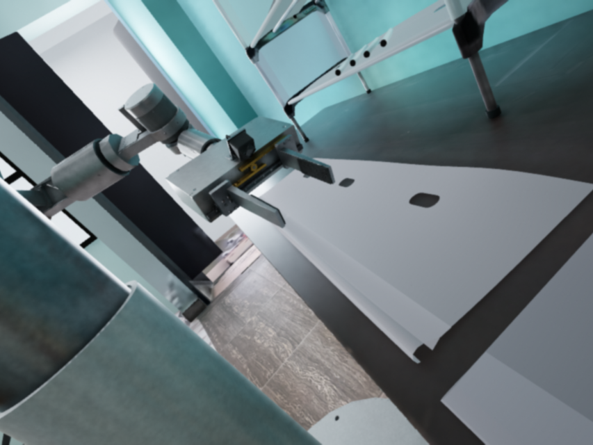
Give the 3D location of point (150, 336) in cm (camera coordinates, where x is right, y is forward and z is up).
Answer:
(-14.2, 31.8, -11.3)

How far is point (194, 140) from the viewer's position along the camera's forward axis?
479 mm

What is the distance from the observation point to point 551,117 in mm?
297

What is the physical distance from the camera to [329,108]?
126.6cm

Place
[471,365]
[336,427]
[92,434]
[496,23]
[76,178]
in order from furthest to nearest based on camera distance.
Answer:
1. [336,427]
2. [496,23]
3. [76,178]
4. [92,434]
5. [471,365]

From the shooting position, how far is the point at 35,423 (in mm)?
267

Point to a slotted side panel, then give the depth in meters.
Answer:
[402,233], 0.296 meters

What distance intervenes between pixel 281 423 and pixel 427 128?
1.548ft

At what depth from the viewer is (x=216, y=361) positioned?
37.9cm

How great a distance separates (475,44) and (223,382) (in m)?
0.476

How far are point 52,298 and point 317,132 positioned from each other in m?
0.855

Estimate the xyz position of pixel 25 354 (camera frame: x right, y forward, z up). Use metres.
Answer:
(-0.214, 0.263, -0.105)

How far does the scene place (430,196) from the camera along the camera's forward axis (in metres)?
0.320

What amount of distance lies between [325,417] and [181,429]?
57.4 centimetres

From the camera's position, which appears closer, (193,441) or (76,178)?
(193,441)

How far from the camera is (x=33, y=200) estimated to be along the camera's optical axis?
552 millimetres

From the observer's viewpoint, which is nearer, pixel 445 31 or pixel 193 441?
pixel 193 441

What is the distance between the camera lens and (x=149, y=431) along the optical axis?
0.299 metres
